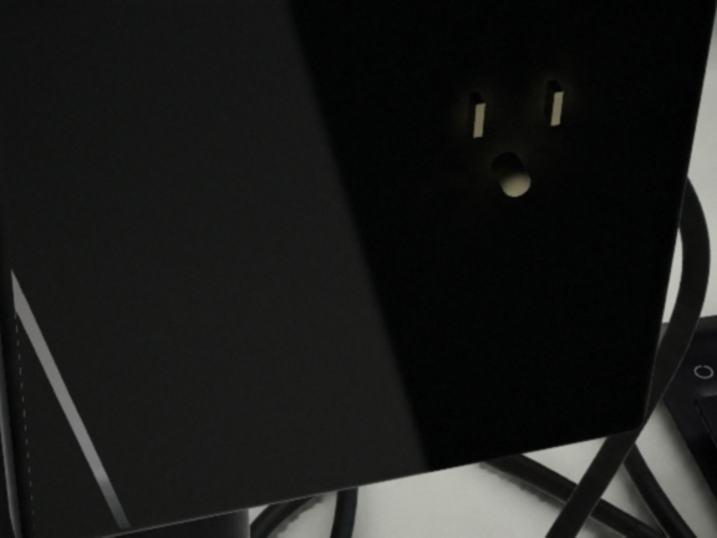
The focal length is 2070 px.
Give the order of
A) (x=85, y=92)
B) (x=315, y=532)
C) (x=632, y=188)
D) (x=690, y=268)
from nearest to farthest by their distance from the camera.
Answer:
(x=85, y=92)
(x=632, y=188)
(x=690, y=268)
(x=315, y=532)

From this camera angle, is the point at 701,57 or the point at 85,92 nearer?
the point at 85,92

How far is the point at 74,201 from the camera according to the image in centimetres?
30.5

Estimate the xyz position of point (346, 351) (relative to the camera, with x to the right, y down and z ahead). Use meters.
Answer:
(-0.002, 0.014, 0.342)

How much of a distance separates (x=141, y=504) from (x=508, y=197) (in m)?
0.082

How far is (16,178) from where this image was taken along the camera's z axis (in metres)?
0.299

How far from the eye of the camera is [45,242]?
308 millimetres

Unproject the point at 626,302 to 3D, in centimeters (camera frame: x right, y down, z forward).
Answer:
(4.6, 0.6, 35.4)

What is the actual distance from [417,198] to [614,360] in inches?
2.32

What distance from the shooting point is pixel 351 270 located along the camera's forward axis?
33.1cm

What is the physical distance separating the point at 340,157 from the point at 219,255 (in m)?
0.025

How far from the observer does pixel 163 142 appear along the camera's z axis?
0.994 ft

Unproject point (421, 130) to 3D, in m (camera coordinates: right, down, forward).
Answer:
(0.010, -0.021, 0.316)

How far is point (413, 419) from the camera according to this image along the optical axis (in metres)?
0.357

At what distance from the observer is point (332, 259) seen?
328 mm

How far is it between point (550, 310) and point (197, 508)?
69 millimetres

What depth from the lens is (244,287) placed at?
0.326 meters

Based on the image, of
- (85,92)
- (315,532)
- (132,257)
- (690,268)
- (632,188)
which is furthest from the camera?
(315,532)

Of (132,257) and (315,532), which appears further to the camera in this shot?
(315,532)

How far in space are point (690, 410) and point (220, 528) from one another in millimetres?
205

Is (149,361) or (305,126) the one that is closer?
(305,126)

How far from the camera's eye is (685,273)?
48.7cm
